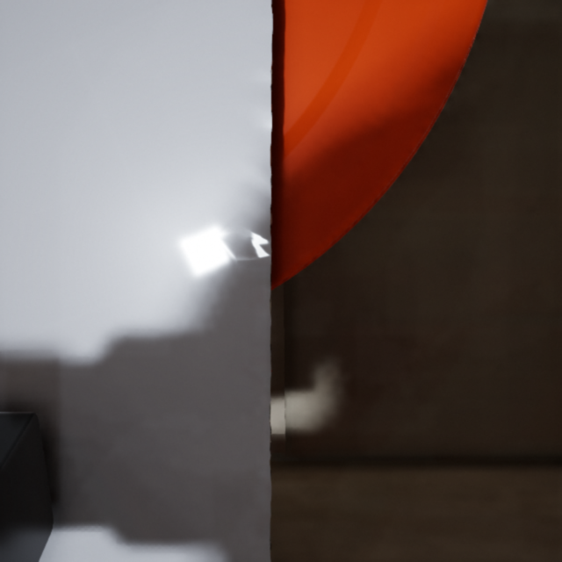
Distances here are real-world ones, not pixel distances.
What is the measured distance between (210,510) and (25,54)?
73 millimetres

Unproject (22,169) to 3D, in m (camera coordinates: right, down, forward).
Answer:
(-0.036, -0.016, 0.093)

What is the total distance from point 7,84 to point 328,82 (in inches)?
1.85

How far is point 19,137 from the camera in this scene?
9.2 centimetres

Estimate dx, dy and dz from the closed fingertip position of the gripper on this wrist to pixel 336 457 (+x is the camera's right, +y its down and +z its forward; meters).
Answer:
(0.011, 0.029, 0.090)

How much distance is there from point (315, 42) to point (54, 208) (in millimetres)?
47

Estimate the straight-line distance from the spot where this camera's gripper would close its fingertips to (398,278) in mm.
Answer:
86

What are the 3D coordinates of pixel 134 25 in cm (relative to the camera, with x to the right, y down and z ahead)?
(-2.0, -3.4, 8.9)

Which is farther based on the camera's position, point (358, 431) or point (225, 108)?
point (358, 431)

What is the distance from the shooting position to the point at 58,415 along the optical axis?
0.333ft

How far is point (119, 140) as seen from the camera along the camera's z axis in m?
0.092

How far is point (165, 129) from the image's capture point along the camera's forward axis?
92 mm

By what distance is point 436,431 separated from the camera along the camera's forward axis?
7.88 inches

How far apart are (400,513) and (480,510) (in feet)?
0.071

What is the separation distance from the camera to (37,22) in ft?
0.291

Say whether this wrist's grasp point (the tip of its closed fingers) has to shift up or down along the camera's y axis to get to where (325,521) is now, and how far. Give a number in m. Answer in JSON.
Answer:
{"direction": "down", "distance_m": 0.038}

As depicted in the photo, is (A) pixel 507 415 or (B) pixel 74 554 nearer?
(B) pixel 74 554

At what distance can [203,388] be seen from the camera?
10.0cm

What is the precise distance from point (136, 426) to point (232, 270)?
29mm

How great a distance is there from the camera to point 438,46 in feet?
0.335

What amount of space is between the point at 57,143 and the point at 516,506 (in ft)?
0.497

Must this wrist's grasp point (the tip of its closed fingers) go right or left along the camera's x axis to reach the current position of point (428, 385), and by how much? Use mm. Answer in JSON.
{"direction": "right", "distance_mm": 37}

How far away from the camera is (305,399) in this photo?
0.649ft

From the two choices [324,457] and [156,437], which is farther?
[324,457]

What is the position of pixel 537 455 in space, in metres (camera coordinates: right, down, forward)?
(0.078, 0.053, 0.202)
